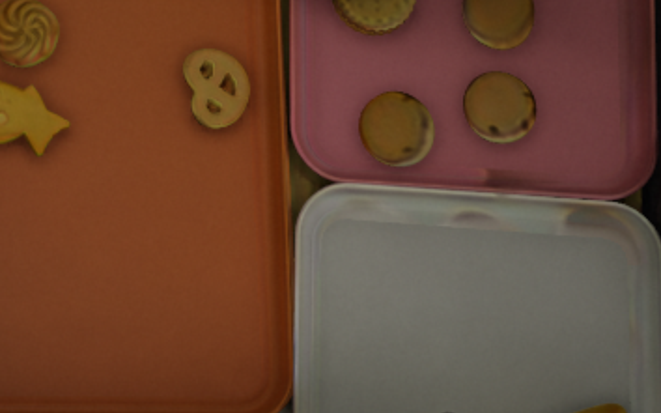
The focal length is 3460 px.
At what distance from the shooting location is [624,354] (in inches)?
77.37

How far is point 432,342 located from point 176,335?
146mm

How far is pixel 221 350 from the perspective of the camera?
1.910 metres

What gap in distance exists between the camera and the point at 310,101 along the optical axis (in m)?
1.960

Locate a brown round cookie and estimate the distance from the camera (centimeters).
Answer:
(505,17), 199.3 centimeters

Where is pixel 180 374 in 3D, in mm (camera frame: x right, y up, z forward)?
(-83, -92, 1901)

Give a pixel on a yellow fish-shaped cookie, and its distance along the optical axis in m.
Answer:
(12, 113), 1.903 m

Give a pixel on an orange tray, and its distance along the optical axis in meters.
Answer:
(129, 238), 1.914 meters

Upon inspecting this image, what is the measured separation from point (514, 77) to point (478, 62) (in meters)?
0.022

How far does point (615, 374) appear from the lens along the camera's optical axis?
6.432ft

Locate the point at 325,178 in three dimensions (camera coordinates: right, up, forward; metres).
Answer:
(-0.003, 0.016, 1.937)

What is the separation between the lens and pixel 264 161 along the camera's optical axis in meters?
1.942

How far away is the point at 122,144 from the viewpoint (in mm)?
1928

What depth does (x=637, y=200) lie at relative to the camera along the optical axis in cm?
199.6

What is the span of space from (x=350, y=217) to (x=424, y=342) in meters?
0.082

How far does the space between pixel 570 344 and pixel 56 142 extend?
312mm

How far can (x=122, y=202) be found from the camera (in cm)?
191.9
